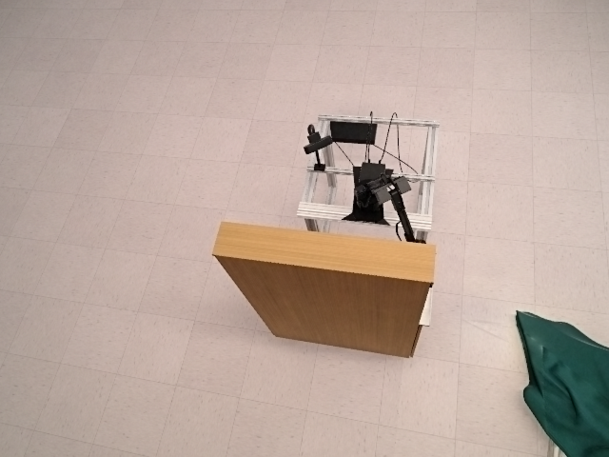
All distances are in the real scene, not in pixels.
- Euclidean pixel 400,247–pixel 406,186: 0.2 metres
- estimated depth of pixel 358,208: 1.8 metres
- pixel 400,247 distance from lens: 1.3 metres
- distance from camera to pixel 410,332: 1.7 metres
